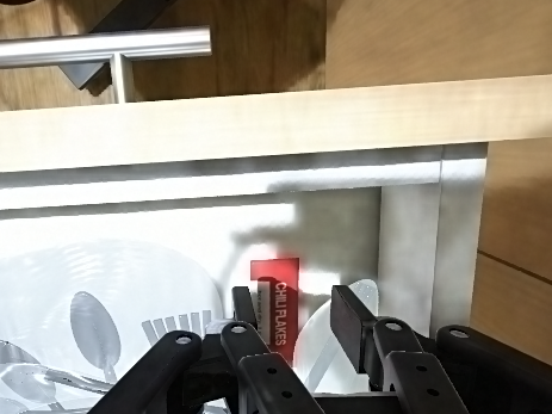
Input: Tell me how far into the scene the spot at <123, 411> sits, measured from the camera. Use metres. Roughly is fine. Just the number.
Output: 0.08
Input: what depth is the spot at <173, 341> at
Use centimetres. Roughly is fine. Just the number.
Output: 11
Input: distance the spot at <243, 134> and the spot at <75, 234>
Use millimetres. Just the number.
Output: 132
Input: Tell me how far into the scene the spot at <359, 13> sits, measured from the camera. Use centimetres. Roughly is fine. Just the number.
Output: 62
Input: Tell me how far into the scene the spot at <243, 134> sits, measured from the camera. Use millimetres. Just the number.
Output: 111
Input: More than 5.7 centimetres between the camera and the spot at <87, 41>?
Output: Yep
